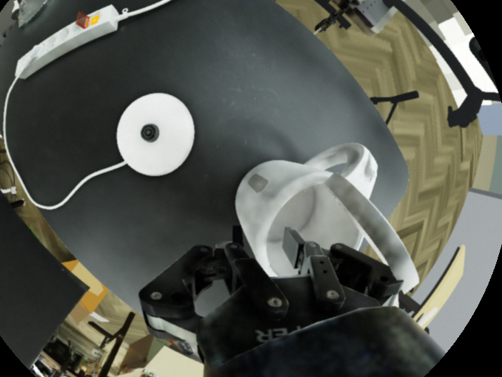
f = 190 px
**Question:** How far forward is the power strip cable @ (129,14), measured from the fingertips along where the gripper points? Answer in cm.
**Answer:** 12.3

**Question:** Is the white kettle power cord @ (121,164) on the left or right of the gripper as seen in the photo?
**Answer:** left

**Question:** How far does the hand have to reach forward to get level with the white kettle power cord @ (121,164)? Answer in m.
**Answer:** 0.137

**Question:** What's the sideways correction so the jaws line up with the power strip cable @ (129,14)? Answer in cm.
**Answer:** left: 21.8

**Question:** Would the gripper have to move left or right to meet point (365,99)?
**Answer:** right

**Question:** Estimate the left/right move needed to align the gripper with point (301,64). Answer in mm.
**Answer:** right: 100

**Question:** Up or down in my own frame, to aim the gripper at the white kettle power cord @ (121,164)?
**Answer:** up

